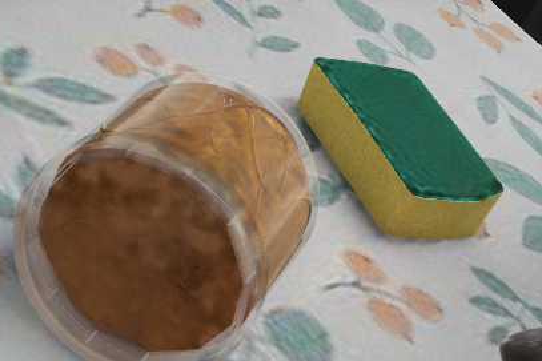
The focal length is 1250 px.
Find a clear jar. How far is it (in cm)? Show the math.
Position in the image: (281, 181)
Opposite edges: (139, 88), (308, 241)
Size in pixels = √((308 - 139)² + (241 - 88)²) = 228 px
Real size ≈ 7.7 cm
Depth = focal length · real size / size in pixels = 1250 · 7.7 / 228 = 42.2 cm
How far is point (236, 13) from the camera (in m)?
0.653
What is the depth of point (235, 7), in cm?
65.7
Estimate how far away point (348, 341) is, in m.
0.487
